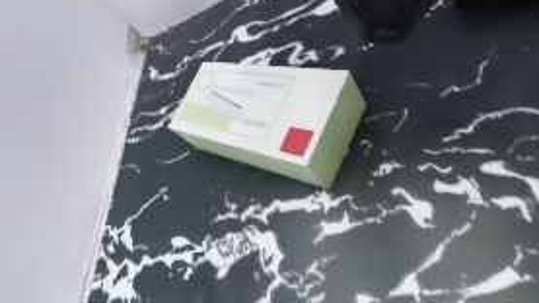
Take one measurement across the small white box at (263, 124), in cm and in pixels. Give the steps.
True size ≈ 6.0 cm
Edge pixels: (251, 165), (282, 66)
Size in pixels = √((282 − 251)² + (165 − 66)²) = 104 px
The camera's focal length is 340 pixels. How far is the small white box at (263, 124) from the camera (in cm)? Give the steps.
Distance = focal length × true size / size in pixels = 340 × 6.0 / 104 = 19.6 cm
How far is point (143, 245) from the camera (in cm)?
24.3
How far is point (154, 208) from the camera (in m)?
0.253
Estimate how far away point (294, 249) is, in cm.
18.0
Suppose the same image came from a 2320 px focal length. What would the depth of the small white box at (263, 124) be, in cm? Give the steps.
Distance = focal length × true size / size in pixels = 2320 × 6.0 / 104 = 133.8 cm
